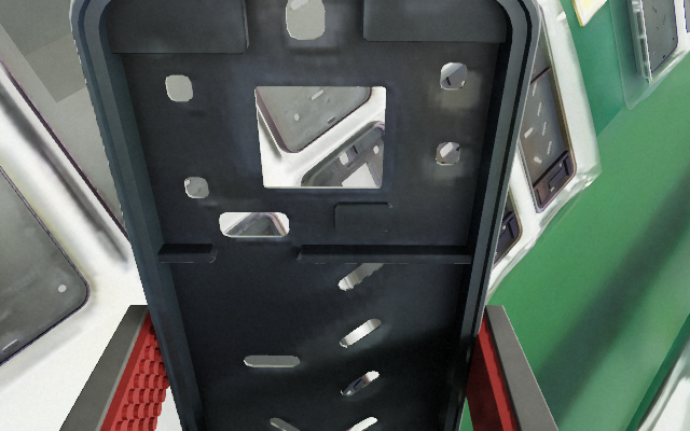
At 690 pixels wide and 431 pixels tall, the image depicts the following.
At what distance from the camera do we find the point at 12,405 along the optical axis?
24.2cm

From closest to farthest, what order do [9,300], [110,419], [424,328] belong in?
[110,419], [424,328], [9,300]

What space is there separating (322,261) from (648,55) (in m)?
0.585

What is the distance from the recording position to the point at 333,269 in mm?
124

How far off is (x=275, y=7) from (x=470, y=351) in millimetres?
86

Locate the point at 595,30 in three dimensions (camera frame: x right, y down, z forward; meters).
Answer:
(0.243, -0.179, 0.537)

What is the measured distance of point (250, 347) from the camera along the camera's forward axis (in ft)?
0.453

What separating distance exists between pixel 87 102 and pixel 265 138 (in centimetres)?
8.9

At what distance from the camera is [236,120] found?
10.3 cm

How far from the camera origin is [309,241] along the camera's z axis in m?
0.119

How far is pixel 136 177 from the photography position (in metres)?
0.105

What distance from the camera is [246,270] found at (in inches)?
4.88

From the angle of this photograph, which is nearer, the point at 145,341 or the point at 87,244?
the point at 145,341

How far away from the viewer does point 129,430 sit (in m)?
0.114

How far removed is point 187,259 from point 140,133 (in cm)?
2.8

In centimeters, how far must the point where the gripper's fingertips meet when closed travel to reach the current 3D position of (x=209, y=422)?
4.6

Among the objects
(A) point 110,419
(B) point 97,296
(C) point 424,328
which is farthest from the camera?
(B) point 97,296

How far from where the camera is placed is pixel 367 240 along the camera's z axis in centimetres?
11.9

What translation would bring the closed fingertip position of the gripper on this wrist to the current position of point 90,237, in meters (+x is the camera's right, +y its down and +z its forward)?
(-0.105, -0.017, 0.098)

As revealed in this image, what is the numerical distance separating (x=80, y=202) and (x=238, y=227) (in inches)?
3.20

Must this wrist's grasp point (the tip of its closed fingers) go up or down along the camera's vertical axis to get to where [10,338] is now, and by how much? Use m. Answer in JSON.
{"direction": "down", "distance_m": 0.025}

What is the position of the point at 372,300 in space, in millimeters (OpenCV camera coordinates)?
(6, 20, 129)

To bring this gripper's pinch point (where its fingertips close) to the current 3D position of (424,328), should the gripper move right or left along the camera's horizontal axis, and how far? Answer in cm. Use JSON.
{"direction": "right", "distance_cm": 2.6}

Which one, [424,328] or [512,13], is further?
[424,328]

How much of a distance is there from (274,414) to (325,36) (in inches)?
4.15

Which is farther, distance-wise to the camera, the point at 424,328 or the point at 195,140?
the point at 424,328

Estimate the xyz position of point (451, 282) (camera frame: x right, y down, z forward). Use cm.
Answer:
(2.4, 1.5, 12.6)
